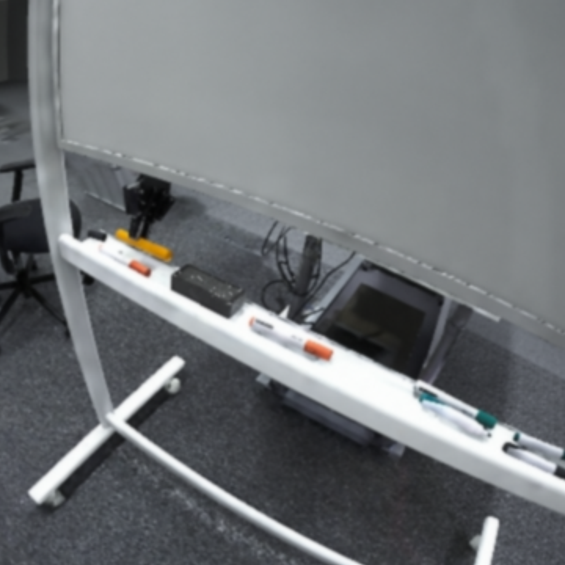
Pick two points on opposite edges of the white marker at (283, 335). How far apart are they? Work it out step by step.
Actual size ~ 9.4 cm
Endpoints: (249, 320), (305, 345)
Apparent size = sqrt((305 - 249)**2 + (345 - 320)**2) = 61 px
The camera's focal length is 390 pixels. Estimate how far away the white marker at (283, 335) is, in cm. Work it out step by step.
Distance from the camera = focal length * actual size / apparent size = 390 * 9.4 / 61 = 60.1 cm
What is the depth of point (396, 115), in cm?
30.6
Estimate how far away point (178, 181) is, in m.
0.470
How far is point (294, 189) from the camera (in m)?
0.401
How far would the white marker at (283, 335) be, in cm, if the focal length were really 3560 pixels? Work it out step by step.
Distance from the camera = focal length * actual size / apparent size = 3560 * 9.4 / 61 = 548.6 cm
